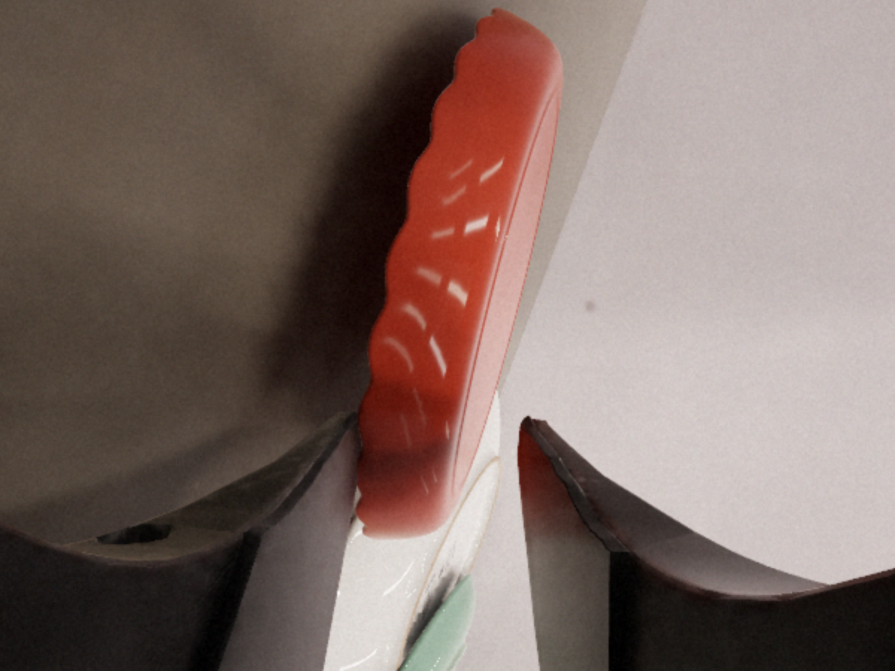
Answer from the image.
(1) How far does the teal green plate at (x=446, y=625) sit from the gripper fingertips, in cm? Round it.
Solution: 21 cm.
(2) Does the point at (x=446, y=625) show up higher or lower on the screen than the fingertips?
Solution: Lower.
